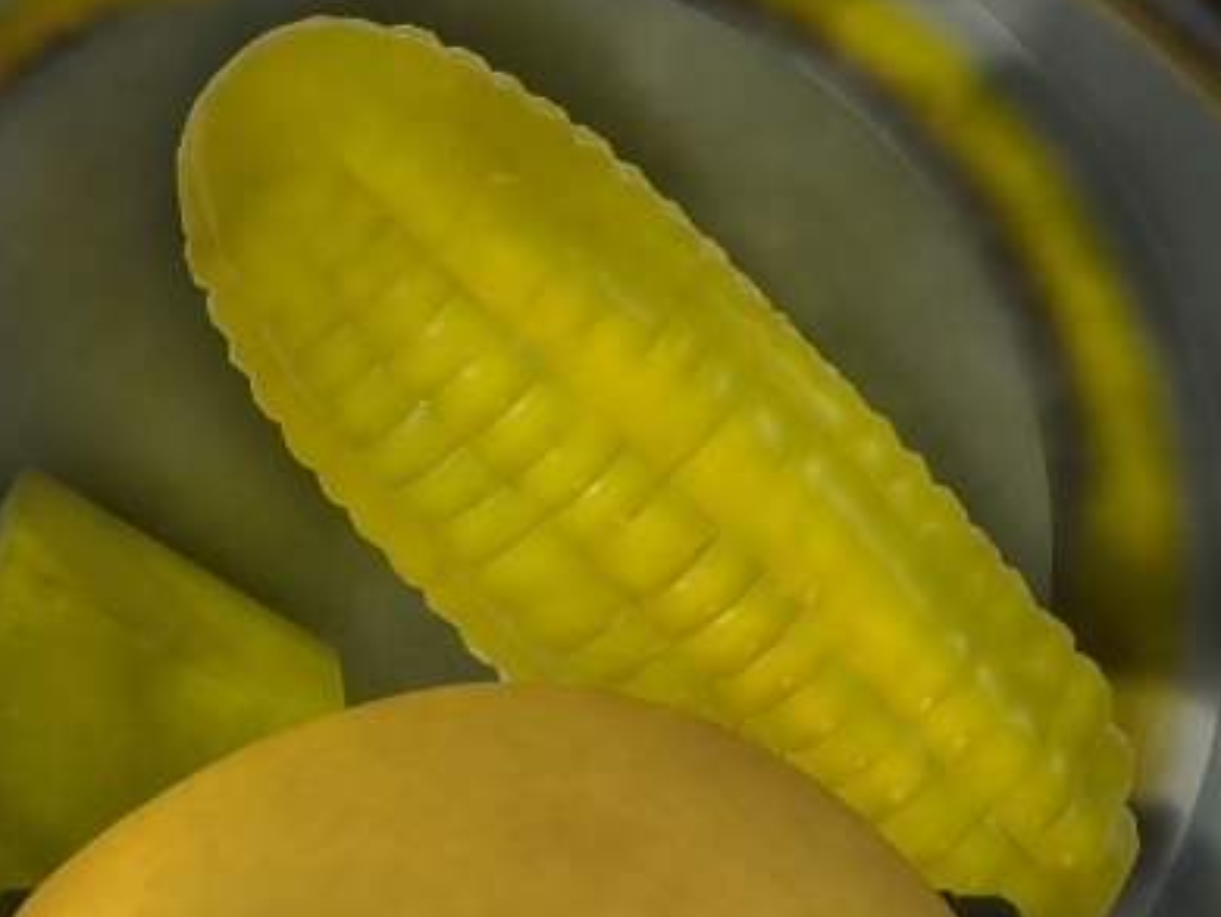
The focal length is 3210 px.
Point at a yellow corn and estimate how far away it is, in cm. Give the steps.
Pixel: (906, 671)
Edge pixels: (489, 663), (812, 347)
Span in the image = sqrt((812 - 489)**2 + (663 - 347)**2) = 452 px
Actual span ~ 3.2 cm
Distance = focal length * actual span / span in the image = 3210 * 3.2 / 452 = 22.7 cm
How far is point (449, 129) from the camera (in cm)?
21.9
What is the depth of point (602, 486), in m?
0.220
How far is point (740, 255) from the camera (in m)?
0.251
